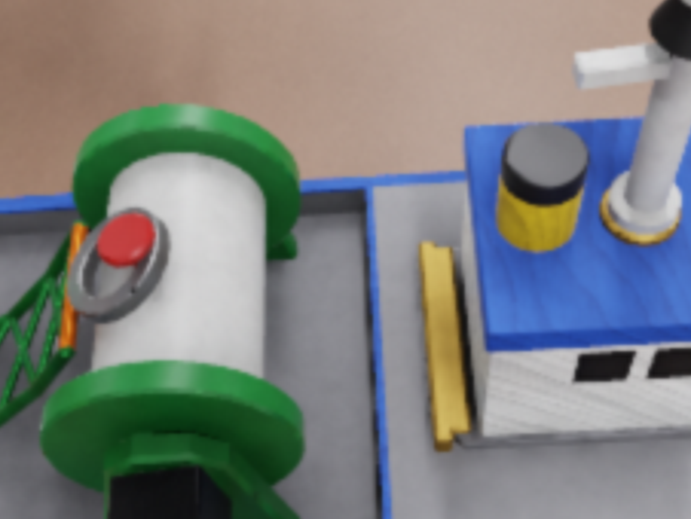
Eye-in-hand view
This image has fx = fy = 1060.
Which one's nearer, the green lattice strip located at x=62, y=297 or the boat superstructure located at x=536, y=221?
boat superstructure
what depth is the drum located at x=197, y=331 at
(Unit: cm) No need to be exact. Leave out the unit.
22
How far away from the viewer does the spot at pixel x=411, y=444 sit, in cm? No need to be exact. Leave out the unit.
25
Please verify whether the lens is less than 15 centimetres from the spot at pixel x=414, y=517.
no
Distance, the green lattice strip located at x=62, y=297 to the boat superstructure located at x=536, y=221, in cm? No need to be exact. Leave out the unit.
11
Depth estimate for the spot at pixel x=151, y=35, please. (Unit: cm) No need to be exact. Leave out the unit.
64
